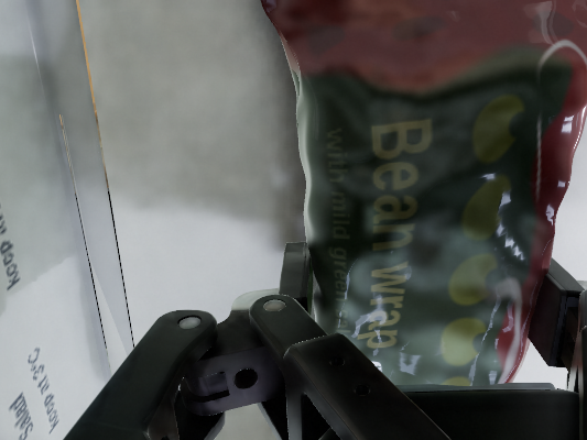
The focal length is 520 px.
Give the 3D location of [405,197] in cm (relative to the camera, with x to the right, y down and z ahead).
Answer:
(2.8, -0.6, 13.0)

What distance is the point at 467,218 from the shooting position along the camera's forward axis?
0.421 feet

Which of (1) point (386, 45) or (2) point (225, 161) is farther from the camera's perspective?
(2) point (225, 161)

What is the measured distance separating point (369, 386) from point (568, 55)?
8.1 centimetres

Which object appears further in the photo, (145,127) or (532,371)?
(532,371)

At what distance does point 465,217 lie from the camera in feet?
0.42

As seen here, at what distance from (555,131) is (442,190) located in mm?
28

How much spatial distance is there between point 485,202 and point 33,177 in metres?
0.13

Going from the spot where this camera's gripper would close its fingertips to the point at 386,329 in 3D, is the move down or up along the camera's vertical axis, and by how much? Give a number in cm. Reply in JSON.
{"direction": "down", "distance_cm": 1.9}

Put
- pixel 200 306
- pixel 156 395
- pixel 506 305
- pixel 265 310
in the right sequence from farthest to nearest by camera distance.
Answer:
pixel 200 306 → pixel 506 305 → pixel 265 310 → pixel 156 395

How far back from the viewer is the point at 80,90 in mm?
158

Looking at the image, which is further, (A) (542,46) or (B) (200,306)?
(B) (200,306)

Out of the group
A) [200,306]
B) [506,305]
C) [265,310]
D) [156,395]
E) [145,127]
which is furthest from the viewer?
[200,306]

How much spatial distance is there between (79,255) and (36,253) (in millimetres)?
20

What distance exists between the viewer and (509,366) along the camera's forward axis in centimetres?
14.8

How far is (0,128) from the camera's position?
14.4 cm

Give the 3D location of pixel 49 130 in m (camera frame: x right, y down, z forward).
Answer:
(-0.075, -0.028, 0.161)

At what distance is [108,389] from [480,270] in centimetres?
9.2

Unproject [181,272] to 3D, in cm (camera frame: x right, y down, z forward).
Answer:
(-4.0, 1.9, 18.7)

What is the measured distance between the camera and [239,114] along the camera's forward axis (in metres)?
0.16

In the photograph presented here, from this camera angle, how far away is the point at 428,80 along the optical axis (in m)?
0.12

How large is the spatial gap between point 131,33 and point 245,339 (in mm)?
93

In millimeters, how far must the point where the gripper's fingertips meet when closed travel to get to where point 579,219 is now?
62

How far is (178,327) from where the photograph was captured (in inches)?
4.40

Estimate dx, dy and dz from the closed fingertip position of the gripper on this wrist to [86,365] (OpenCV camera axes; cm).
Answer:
(-11.4, 4.2, 3.2)

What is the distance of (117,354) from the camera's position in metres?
0.21

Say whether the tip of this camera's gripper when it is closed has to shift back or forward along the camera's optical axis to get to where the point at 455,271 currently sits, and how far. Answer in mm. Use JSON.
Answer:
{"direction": "back", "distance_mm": 31}
